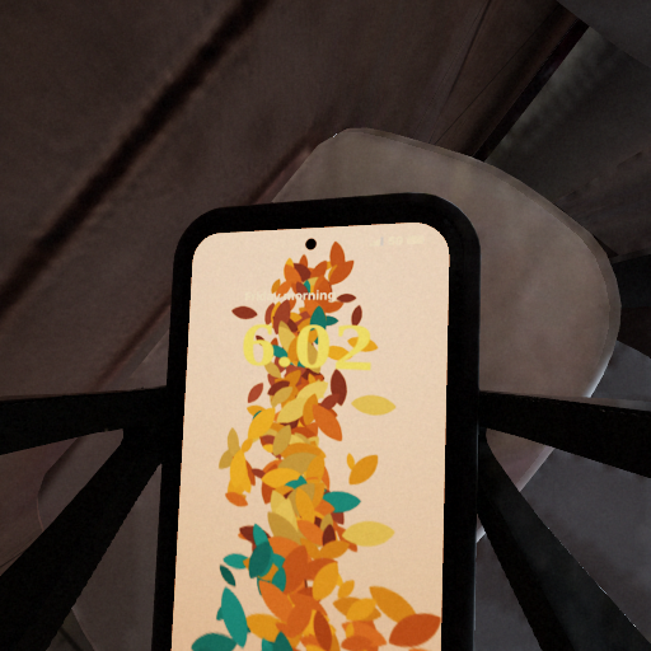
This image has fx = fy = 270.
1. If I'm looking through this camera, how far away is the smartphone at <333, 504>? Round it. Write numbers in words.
seven centimetres
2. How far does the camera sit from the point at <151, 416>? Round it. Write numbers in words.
seven centimetres
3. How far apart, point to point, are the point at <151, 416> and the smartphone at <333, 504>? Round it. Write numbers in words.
five centimetres
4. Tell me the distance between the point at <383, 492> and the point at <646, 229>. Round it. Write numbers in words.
one hundred seventeen centimetres
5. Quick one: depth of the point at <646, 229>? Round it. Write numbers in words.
seventy-five centimetres
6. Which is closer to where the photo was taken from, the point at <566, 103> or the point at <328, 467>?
the point at <328, 467>
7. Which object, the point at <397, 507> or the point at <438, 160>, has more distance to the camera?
the point at <438, 160>
